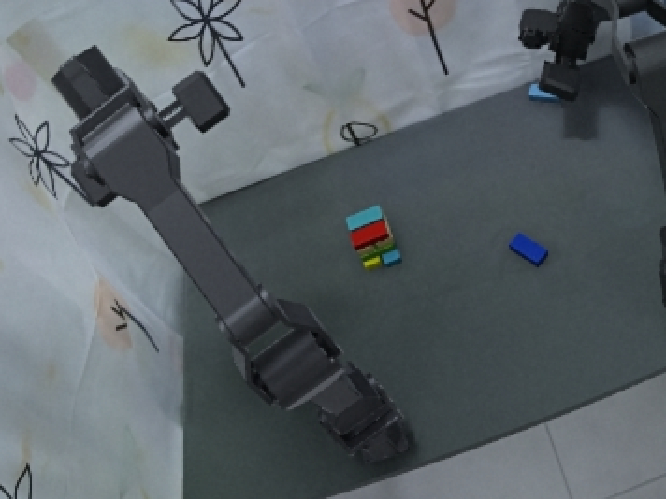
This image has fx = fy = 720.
Pixel column 272, row 79 lies at roughly 1.168 m from the camera.
Checking pixel column 410, row 90 against pixel column 32, row 187, the one with less depth is pixel column 32, row 187.
The camera sees pixel column 333, row 251 at a depth of 1.180 m.
The scene depth at pixel column 51, row 369 is 0.794 m.
The straight-line distance between pixel column 32, row 187 and pixel column 272, row 79 is 0.436 m.
